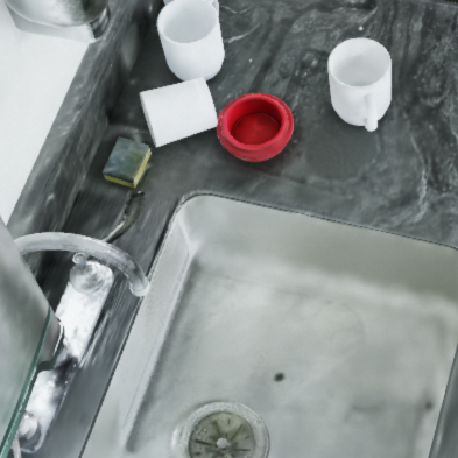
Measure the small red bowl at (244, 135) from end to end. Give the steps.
True size: about 9.8 cm
Edges: (216, 127), (293, 127)
Size in the image = 293 - 216 = 77 px
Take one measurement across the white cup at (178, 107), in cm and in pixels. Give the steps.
True size: about 6.7 cm
Edges: (171, 85), (187, 136)
Size in the image = sqrt((187 - 171)^2 + (136 - 85)^2) = 53 px
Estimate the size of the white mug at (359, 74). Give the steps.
True size: about 11.2 cm
Edges: (359, 38), (359, 125)
Size in the image = 125 - 38 = 87 px
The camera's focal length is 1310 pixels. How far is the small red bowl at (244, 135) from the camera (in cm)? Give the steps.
Depth = focal length * true size / size in the image = 1310 * 9.8 / 77 = 166.7 cm
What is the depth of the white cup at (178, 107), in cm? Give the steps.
Depth = focal length * true size / size in the image = 1310 * 6.7 / 53 = 165.6 cm
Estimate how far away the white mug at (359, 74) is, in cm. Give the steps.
Depth = focal length * true size / size in the image = 1310 * 11.2 / 87 = 168.6 cm
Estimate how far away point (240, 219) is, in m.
1.68
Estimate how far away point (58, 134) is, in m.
1.59
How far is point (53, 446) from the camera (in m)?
1.49
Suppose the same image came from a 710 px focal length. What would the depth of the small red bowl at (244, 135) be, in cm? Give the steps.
Depth = focal length * true size / size in the image = 710 * 9.8 / 77 = 90.4 cm
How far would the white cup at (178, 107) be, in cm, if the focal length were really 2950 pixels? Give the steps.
Depth = focal length * true size / size in the image = 2950 * 6.7 / 53 = 372.9 cm
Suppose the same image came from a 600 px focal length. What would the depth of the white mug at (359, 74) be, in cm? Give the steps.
Depth = focal length * true size / size in the image = 600 * 11.2 / 87 = 77.2 cm
